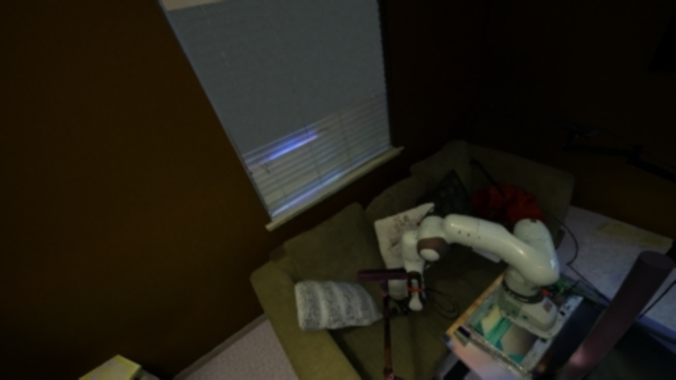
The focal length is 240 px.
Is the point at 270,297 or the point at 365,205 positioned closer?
the point at 270,297

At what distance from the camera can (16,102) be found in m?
0.86

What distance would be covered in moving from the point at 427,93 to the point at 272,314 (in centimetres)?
197.1

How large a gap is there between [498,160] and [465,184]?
0.29 metres

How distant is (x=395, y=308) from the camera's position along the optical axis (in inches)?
56.58

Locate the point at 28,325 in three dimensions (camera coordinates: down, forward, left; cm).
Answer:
(64.0, 113.1, 146.4)

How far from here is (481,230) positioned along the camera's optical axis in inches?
32.80

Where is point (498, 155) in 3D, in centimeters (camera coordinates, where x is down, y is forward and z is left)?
(-27.6, 188.8, -126.7)

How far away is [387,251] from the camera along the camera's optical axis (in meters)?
1.57

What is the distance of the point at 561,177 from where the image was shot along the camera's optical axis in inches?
62.39

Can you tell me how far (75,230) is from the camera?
42.95 inches

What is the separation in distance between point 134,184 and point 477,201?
2.24 metres

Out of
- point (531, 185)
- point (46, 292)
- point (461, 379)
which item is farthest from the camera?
point (531, 185)

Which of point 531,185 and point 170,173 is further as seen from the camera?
point 531,185

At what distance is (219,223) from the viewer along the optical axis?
1453 millimetres

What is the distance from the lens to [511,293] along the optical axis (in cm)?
93.0

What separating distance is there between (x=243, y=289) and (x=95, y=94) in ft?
4.57

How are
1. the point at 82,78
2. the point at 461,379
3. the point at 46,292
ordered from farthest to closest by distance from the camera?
the point at 461,379, the point at 46,292, the point at 82,78

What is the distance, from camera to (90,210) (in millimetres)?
1092

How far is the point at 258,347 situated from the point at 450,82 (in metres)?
2.71

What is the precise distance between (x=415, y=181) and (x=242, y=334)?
1806 millimetres

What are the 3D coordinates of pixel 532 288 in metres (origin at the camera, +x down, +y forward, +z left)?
(0.356, 0.865, -0.705)

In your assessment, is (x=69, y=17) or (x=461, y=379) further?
(x=461, y=379)
